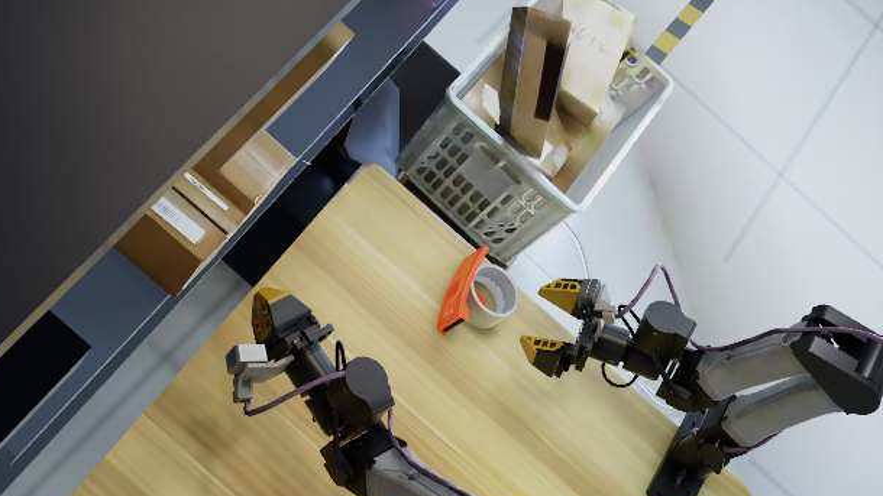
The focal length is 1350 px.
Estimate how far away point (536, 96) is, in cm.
247.0
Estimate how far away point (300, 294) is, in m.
1.917
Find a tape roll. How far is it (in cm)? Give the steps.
Location: (474, 308)
Endpoints: (438, 314), (508, 273)
Apparent size = sqrt((508 - 438)^2 + (314 - 273)^2) = 81 px
Actual size: about 12.7 cm
Depth = focal length * actual size / apparent size = 1350 * 12.7 / 81 = 211.7 cm
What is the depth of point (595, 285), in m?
1.909
